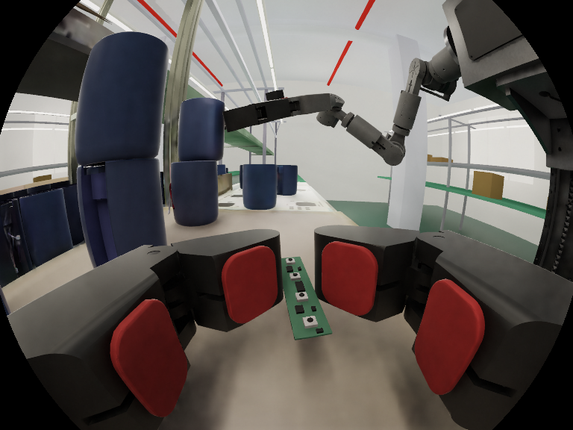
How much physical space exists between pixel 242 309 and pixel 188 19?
2.483ft

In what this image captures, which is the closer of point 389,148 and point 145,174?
point 145,174

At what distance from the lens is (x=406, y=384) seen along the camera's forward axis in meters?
0.070

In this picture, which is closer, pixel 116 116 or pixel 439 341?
pixel 439 341

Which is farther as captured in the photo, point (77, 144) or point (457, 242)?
point (77, 144)

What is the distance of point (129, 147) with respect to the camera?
0.391 ft

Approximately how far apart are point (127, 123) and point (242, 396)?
0.626 feet

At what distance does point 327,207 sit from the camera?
57.2 centimetres

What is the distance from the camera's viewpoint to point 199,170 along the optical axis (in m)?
0.315

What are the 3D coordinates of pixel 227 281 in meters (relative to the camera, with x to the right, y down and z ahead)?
(-0.023, 0.026, 0.076)

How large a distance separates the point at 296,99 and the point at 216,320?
0.433 meters

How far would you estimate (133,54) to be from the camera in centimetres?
9.4

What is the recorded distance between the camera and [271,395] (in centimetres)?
7.3

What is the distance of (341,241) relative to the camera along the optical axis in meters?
0.090

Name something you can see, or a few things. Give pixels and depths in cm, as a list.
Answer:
- dark blue speaker shell (262, 197): 49.3 cm
- green circuit board (307, 322): 8.3 cm

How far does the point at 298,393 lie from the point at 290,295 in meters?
0.054

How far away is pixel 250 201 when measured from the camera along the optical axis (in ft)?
1.636

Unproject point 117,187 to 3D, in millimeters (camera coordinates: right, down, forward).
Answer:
(-130, -22, 119)
